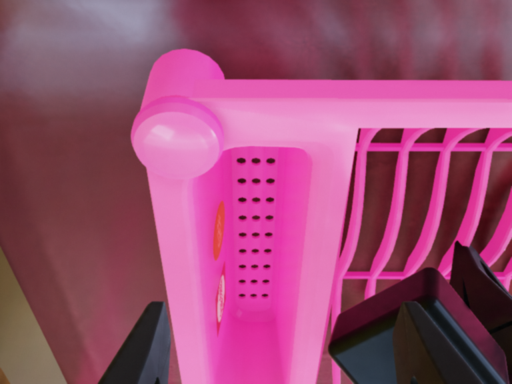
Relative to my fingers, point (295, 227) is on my right.
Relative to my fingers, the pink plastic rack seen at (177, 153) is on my left.
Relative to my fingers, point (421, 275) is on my right.
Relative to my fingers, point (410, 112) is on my right.
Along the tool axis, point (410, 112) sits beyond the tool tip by 3 inches.
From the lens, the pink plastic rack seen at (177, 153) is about 7 inches away.
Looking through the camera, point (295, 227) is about 9 inches away.
